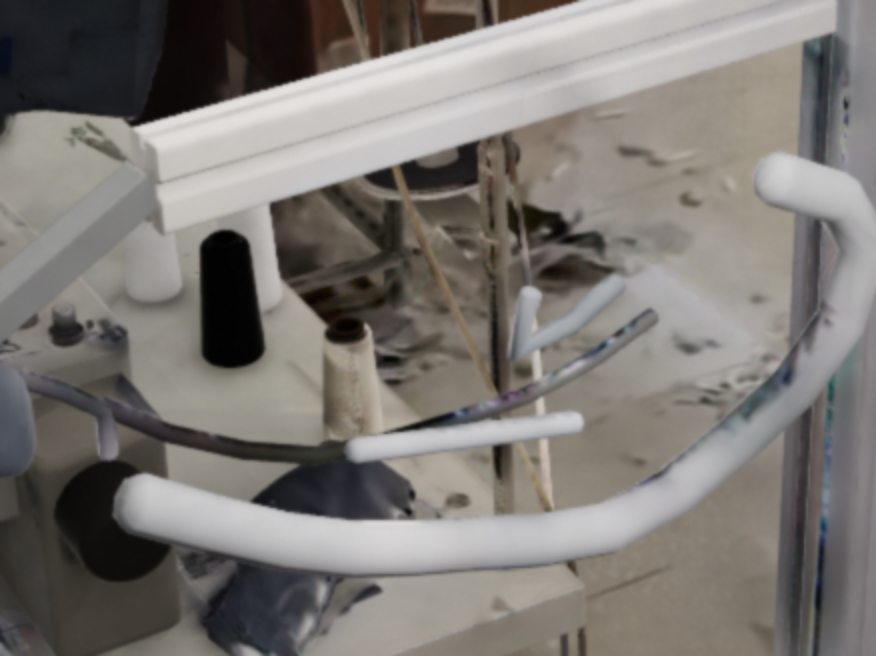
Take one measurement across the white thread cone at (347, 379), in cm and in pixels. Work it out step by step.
Actual span: about 4.4 cm
Edge pixels: (322, 379), (377, 379)
Span in the image = 377 - 322 = 55 px
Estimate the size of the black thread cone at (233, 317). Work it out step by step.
Actual span: about 11.8 cm
Edge pixels: (233, 230), (233, 367)
Span in the image = 367 - 230 = 137 px
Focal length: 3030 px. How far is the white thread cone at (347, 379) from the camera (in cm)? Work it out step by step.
Depth = focal length * actual span / span in the image = 3030 * 4.4 / 55 = 242.4 cm
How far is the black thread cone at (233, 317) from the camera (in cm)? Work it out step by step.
Depth = focal length * actual span / span in the image = 3030 * 11.8 / 137 = 261.0 cm
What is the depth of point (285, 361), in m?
2.58
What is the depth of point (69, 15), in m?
2.21
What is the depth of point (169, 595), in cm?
224.2
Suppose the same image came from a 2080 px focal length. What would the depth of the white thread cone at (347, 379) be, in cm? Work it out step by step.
Depth = focal length * actual span / span in the image = 2080 * 4.4 / 55 = 166.4 cm
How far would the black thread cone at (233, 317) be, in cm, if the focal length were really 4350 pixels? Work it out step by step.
Depth = focal length * actual span / span in the image = 4350 * 11.8 / 137 = 374.7 cm
